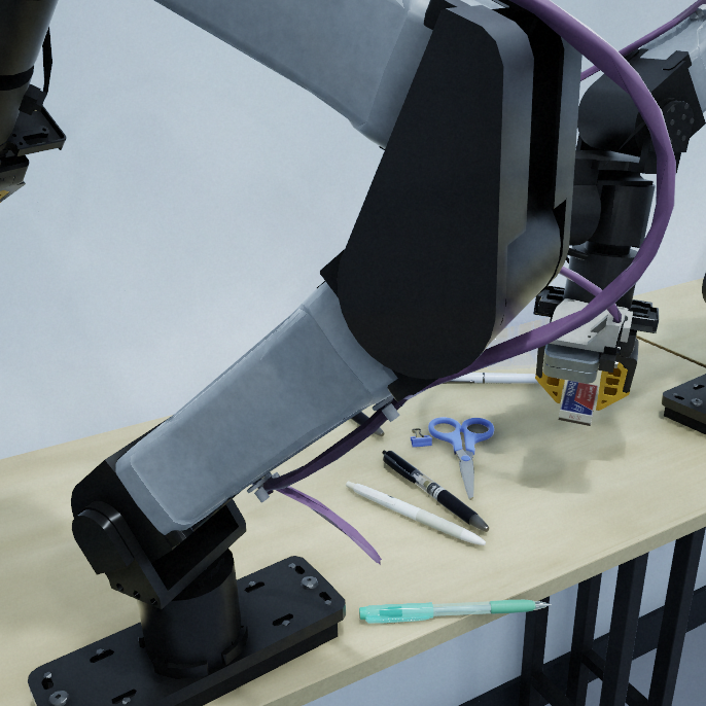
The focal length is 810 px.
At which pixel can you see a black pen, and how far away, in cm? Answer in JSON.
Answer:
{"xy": [442, 497], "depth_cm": 68.6}

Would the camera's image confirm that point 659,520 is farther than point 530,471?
No

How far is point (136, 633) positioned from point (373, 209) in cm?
36.9

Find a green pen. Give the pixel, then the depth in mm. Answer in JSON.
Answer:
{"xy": [368, 612], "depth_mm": 561}

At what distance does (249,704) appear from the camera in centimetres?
50.2

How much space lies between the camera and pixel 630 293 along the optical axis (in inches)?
26.65

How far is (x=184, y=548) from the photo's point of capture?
19.34 inches

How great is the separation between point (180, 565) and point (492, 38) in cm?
35.2

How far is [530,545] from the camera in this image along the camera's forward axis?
639 mm

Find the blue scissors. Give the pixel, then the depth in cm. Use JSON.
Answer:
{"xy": [467, 463], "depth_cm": 74.3}

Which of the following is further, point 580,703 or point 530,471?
point 580,703

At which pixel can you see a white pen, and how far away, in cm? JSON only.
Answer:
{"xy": [381, 497], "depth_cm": 68.8}

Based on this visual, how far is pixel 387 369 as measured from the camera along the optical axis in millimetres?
322

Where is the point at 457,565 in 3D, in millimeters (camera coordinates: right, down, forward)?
(81, 164, 619)

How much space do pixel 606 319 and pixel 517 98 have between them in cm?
39.1

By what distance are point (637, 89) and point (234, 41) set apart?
0.497 ft

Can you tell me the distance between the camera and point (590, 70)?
26.30 inches

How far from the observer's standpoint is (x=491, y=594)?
0.59 metres

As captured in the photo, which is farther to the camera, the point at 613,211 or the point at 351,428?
the point at 351,428

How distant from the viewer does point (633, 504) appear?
0.69 meters

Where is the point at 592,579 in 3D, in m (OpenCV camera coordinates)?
(0.376, 0.357, 1.262)
